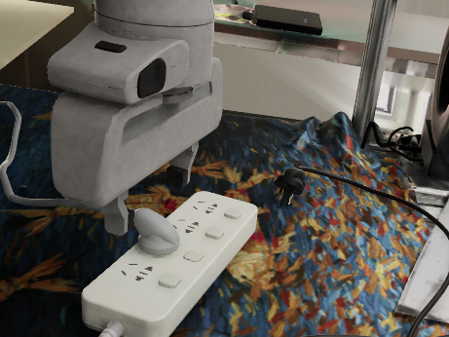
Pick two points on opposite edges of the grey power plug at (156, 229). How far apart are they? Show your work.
Physical size ≈ 3.7 cm
Edge pixels: (156, 212), (156, 254)
Size in pixels = 254 - 212 = 42 px
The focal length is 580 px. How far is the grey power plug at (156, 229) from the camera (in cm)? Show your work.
Depth = focal length · physical size / size in pixels = 580 · 3.7 / 42 = 51.1 cm
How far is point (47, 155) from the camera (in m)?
0.718
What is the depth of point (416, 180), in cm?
77.4
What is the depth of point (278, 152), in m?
0.819
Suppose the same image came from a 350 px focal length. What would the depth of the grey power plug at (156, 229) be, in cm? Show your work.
Depth = focal length · physical size / size in pixels = 350 · 3.7 / 42 = 30.8 cm
